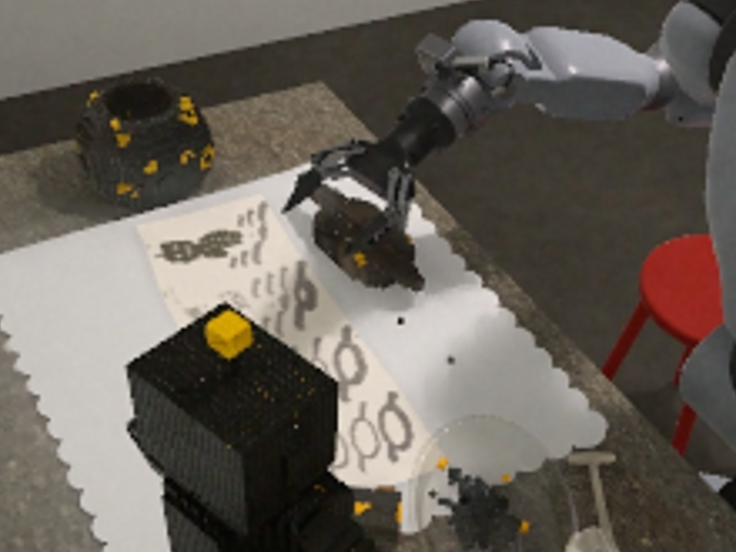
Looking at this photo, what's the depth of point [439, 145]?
4 feet
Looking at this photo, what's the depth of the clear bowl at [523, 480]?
4 feet
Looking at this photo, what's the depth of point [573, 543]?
3 feet
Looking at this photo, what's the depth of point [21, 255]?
5 feet
